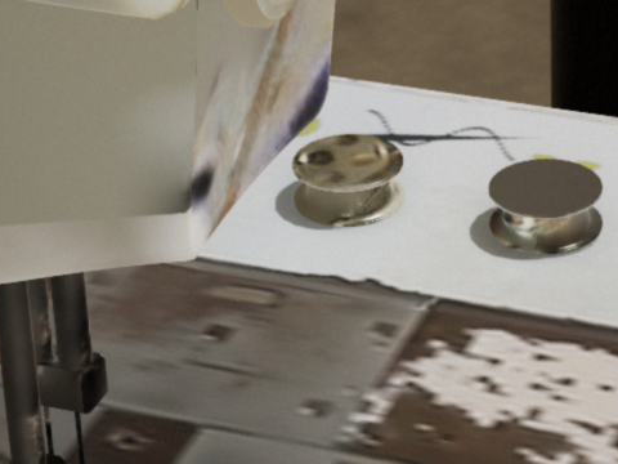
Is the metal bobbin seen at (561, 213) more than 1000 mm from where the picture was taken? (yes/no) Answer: no
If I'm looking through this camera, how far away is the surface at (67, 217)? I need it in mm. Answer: 535
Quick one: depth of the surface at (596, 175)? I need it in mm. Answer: 700
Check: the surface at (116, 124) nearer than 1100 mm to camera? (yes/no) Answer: yes
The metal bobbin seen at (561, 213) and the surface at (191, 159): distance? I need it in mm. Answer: 181
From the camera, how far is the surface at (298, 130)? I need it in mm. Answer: 571
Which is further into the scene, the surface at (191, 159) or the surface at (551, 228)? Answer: surface at (551, 228)
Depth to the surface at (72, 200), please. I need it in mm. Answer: 533
